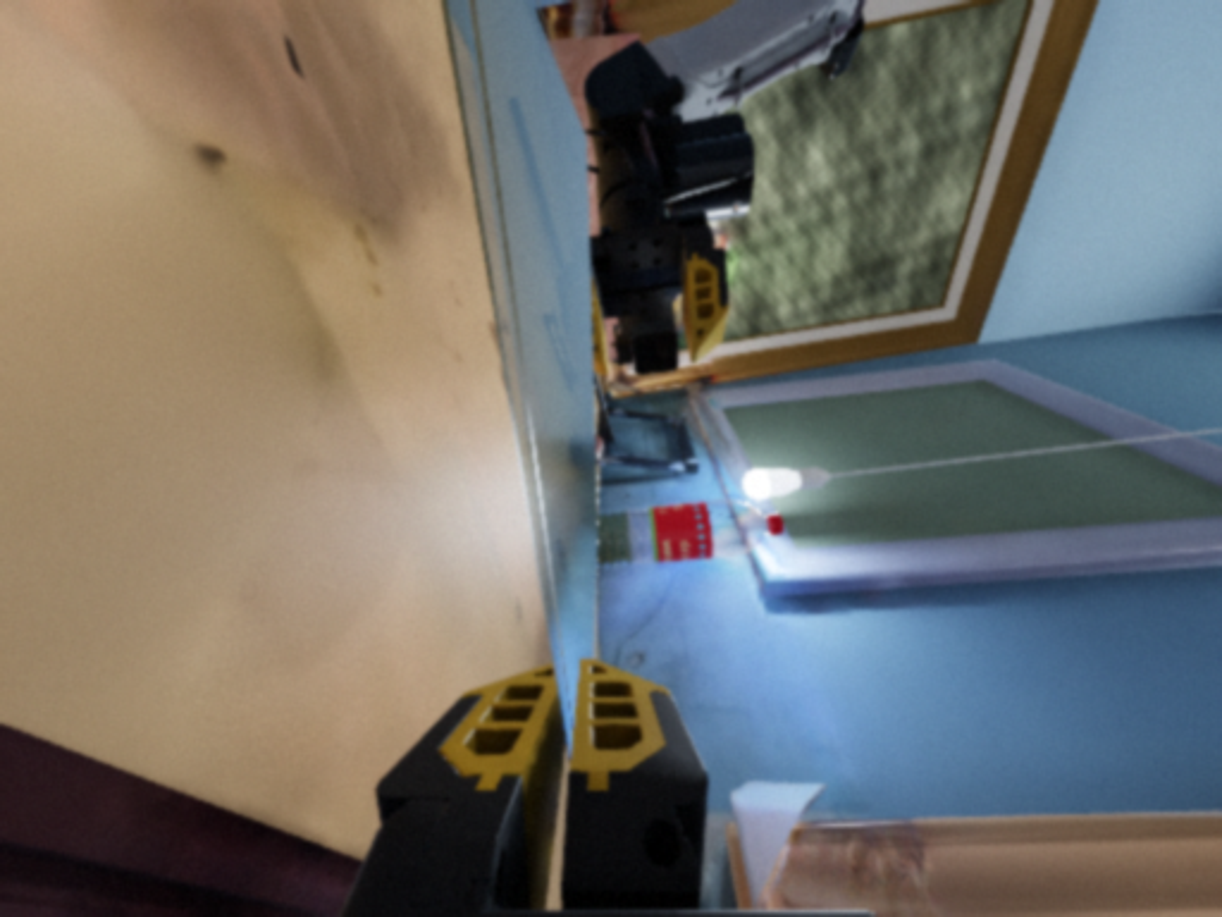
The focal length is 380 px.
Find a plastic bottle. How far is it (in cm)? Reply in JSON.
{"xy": [616, 536], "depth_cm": 52.0}
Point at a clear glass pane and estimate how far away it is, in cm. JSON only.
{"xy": [509, 41], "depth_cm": 4.2}
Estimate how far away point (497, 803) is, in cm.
6.3
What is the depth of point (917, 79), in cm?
85.9
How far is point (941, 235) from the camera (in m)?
1.024
